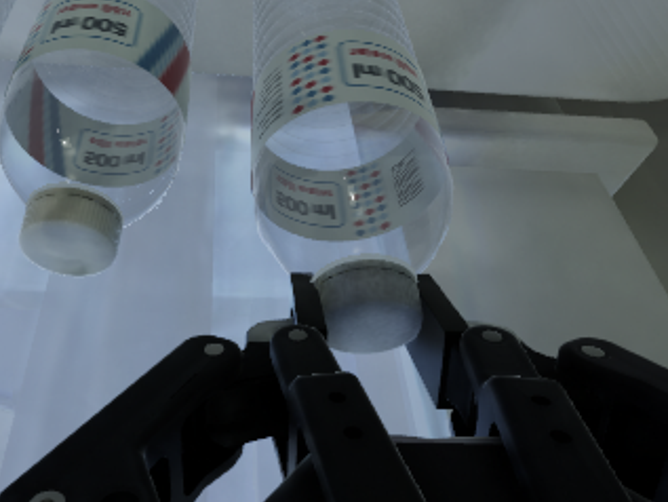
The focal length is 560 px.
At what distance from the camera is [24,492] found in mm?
74

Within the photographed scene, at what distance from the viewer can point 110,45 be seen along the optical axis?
17.1 centimetres

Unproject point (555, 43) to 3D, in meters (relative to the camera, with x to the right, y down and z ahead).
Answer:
(0.128, -0.125, 0.358)

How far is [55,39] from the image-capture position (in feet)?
0.554

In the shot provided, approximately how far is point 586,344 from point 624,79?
1.044 ft

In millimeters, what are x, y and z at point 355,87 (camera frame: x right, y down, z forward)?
(5, -49, 167)

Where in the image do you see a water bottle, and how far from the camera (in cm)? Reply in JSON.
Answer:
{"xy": [374, 144], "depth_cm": 15.5}

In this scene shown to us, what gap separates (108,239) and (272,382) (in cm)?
7.4

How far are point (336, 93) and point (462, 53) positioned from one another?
0.216m

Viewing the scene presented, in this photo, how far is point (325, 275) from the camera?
0.152m

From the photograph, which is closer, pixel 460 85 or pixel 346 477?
pixel 346 477

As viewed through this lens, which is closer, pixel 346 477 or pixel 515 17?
pixel 346 477

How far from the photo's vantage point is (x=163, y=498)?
100mm

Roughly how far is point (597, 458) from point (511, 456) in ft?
0.038

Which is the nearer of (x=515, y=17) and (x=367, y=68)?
(x=367, y=68)

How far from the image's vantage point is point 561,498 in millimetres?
79

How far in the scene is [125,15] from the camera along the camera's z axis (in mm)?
183

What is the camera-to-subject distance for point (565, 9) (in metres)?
0.341
